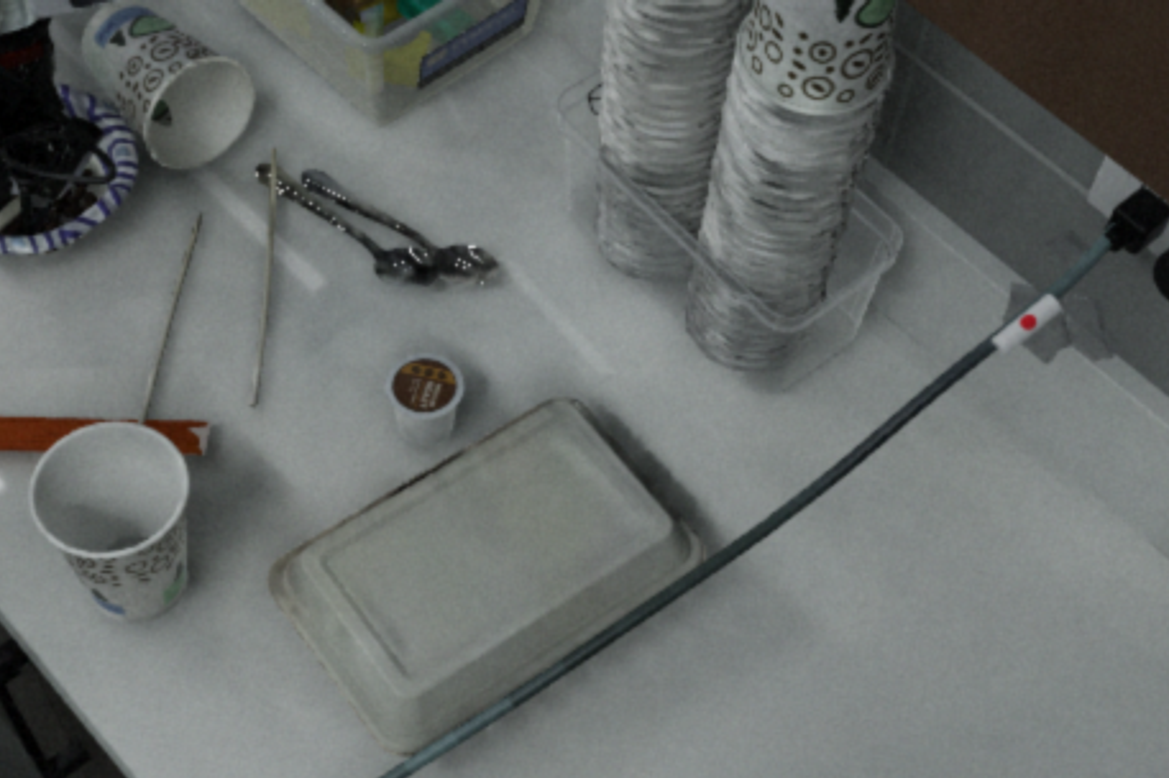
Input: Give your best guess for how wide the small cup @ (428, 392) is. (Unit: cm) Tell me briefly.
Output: To fit around the small cup @ (428, 392), the fingers should spread 4.5 cm.
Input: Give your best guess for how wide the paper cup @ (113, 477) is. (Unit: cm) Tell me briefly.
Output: Width-wise, the paper cup @ (113, 477) comes in at 8.3 cm.
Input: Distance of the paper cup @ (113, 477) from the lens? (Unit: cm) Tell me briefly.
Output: The paper cup @ (113, 477) appears at a camera distance of 109.2 cm.
